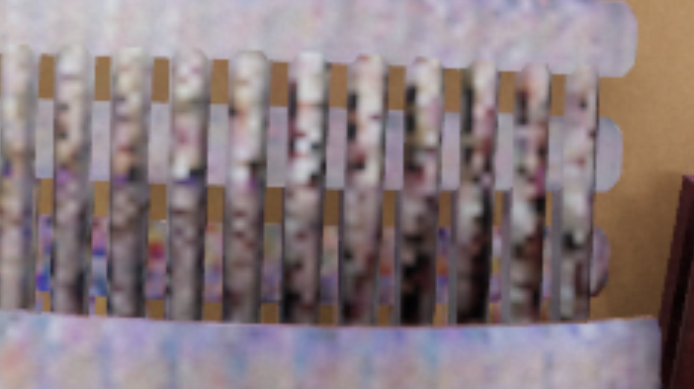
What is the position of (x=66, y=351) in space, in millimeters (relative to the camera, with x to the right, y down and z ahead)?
(-23, 13, 73)

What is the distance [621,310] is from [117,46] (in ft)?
0.190

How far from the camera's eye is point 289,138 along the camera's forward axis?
7.8cm

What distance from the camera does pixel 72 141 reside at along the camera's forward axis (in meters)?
0.077

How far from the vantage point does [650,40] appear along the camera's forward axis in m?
0.088

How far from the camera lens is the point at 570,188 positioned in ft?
0.278

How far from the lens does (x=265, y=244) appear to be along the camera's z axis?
81 mm

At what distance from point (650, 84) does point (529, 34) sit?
0.017 m

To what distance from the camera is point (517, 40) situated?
80 millimetres

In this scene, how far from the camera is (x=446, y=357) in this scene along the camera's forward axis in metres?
0.074

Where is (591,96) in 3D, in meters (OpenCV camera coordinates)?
(0.023, -0.009, 0.084)

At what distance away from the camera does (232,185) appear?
0.077m
